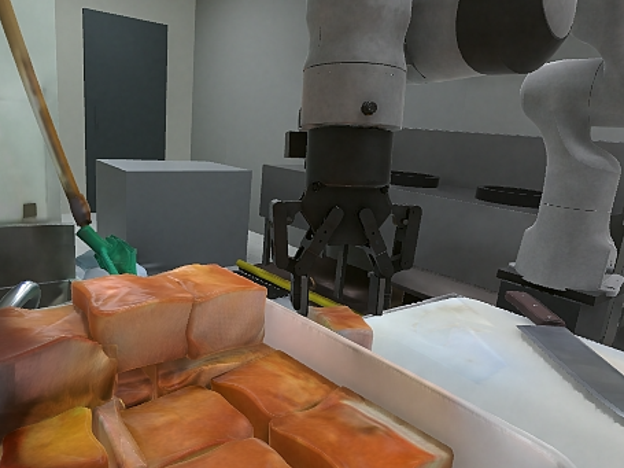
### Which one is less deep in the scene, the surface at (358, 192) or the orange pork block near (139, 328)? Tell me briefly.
That's the orange pork block near (139, 328).

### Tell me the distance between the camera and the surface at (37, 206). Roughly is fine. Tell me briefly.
Maybe 106 centimetres.

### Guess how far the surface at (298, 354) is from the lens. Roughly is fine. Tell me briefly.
The depth is 41 centimetres.

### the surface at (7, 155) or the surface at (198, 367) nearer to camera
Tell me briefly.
The nearer one is the surface at (198, 367).

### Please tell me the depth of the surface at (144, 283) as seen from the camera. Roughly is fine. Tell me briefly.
The depth is 38 centimetres.

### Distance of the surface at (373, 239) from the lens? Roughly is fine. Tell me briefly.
Maybe 44 centimetres.

